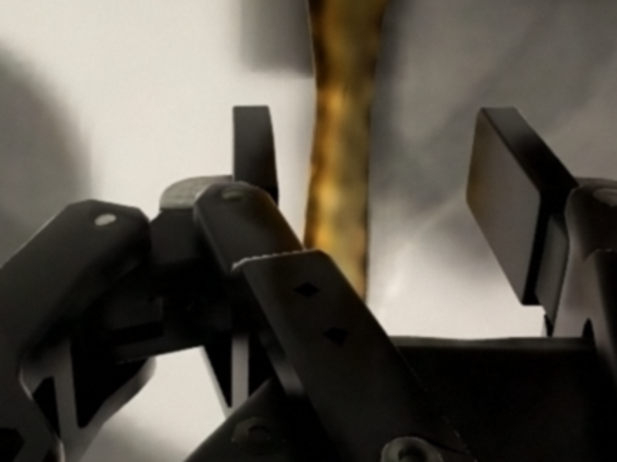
Question: What's the approach-axis offset to the spot at pixel [424, 79] from the fingertips in inches?
Answer: The spot at pixel [424, 79]: 2.3 in.

Question: What's the approach-axis offset to the spot at pixel [23, 125] from the fingertips in inches?
Answer: About 2.3 in along the axis.

Question: Is the gripper lined up with the spot at pixel [23, 125] to within 2 in? Write 1 for yes and 0 for no.
Answer: 0

Question: left or right for the spot at pixel [424, 79]
Answer: Right, no doubt.

